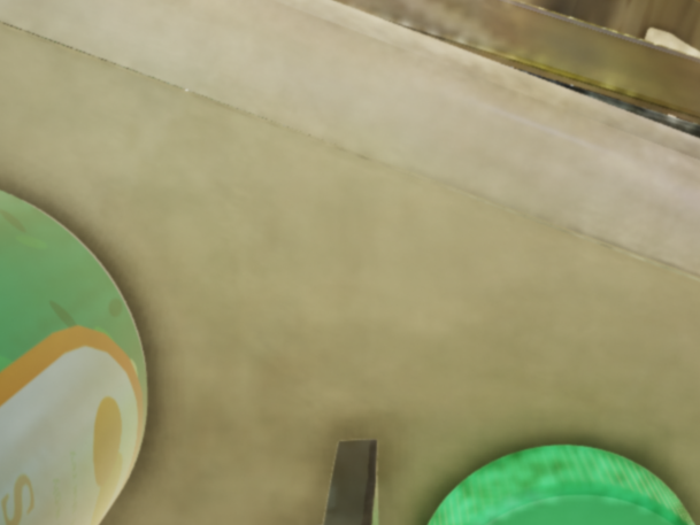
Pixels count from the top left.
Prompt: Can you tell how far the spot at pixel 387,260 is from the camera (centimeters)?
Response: 16.8 cm

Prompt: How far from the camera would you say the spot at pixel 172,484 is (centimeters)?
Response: 18.0 cm

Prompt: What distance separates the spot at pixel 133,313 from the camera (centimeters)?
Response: 17.3 cm

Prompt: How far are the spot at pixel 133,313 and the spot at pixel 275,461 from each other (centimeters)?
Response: 4.1 cm

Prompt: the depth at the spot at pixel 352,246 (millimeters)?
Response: 168 mm

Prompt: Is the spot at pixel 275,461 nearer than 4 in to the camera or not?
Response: no

